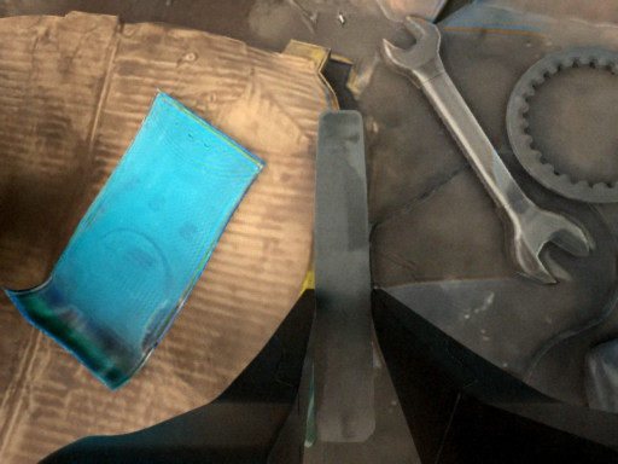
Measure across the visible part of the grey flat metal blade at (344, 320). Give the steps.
True size ≈ 15.0 cm
Opposite edges: (344, 110), (344, 441)
Apparent size = 441 − 110 = 331 px
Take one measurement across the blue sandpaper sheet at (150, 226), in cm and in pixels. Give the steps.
True size ≈ 16.0 cm
Opposite edges: (59, 344), (223, 133)
Apparent size = √((223 − 59)² + (344 − 133)²) = 267 px
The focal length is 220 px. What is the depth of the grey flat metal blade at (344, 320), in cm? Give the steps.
Depth = focal length × true size ÷ apparent size = 220 × 15.0 ÷ 331 = 10.0 cm
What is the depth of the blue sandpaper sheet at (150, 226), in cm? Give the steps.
Depth = focal length × true size ÷ apparent size = 220 × 16.0 ÷ 267 = 13.2 cm
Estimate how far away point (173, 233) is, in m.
0.142
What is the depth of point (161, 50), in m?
0.159
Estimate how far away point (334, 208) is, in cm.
10.5
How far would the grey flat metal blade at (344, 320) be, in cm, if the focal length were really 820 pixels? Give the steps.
Depth = focal length × true size ÷ apparent size = 820 × 15.0 ÷ 331 = 37.2 cm
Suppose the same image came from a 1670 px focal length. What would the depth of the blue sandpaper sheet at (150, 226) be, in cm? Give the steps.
Depth = focal length × true size ÷ apparent size = 1670 × 16.0 ÷ 267 = 100.1 cm
